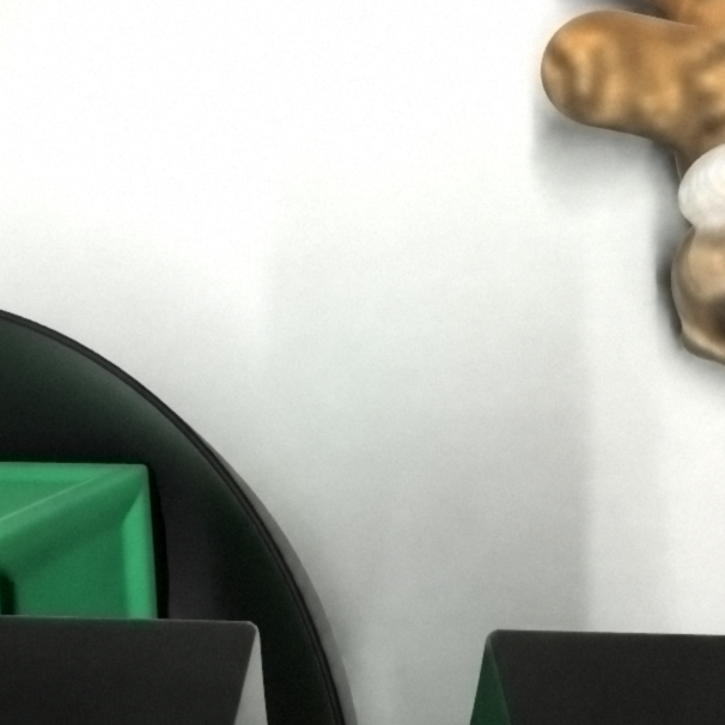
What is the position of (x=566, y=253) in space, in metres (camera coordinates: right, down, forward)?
(0.055, -0.030, 0.252)

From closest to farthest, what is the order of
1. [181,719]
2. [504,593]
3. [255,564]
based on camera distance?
[181,719] < [255,564] < [504,593]

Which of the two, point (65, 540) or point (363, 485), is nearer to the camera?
point (65, 540)

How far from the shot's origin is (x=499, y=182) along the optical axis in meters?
0.26

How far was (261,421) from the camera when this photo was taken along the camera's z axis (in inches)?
10.31

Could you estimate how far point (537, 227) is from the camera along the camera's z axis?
0.835 ft

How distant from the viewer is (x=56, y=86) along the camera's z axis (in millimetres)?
294

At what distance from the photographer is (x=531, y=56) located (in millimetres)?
263

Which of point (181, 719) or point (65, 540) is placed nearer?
point (181, 719)

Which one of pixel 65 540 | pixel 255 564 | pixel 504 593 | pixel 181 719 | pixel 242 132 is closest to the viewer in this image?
pixel 181 719

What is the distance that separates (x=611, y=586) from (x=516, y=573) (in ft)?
0.08

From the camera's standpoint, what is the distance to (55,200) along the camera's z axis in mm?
287

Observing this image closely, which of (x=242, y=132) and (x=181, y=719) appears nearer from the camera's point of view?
(x=181, y=719)

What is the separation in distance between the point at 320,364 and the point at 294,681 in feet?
0.33

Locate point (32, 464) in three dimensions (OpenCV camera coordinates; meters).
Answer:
(-0.068, 0.021, 0.192)

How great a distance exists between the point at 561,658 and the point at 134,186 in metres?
0.26

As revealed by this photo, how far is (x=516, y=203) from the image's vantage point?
25.7 centimetres

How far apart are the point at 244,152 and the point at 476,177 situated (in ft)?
0.23

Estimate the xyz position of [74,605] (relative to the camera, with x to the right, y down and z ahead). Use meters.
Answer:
(-0.051, 0.043, 0.165)

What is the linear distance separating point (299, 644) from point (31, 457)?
0.07m

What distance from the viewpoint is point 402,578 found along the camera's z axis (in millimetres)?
247

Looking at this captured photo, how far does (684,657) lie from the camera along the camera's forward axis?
50 mm

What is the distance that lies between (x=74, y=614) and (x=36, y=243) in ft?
0.51
